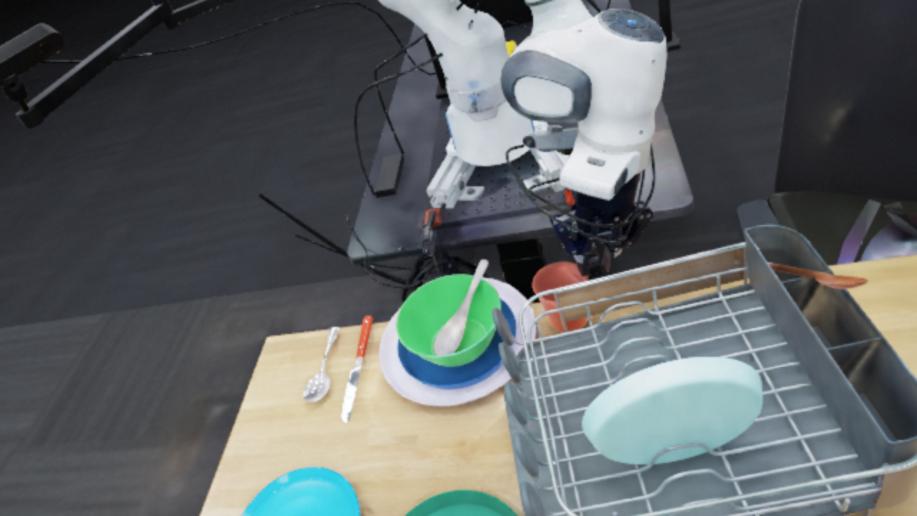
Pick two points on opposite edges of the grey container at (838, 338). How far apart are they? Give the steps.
Physical size ≈ 30.3 cm
Edges: (768, 225), (913, 457)
Apparent size = √((913 - 768)² + (457 - 225)²) = 274 px
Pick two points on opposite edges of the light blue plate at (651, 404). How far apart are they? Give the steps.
Physical size ≈ 17.6 cm
Edges: (583, 429), (762, 389)
Apparent size = √((762 - 583)² + (429 - 389)²) = 183 px
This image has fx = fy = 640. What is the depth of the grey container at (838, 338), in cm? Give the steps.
Distance from the camera = focal length · physical size / apparent size = 640 · 30.3 / 274 = 70.8 cm
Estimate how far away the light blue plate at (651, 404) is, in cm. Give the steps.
Distance from the camera = focal length · physical size / apparent size = 640 · 17.6 / 183 = 61.6 cm
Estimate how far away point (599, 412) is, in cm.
63.8
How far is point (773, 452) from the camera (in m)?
0.703
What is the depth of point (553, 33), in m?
0.724
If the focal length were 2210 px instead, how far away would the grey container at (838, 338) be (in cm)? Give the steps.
Distance from the camera = focal length · physical size / apparent size = 2210 · 30.3 / 274 = 244.4 cm
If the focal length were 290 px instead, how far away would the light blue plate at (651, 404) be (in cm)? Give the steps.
Distance from the camera = focal length · physical size / apparent size = 290 · 17.6 / 183 = 27.9 cm
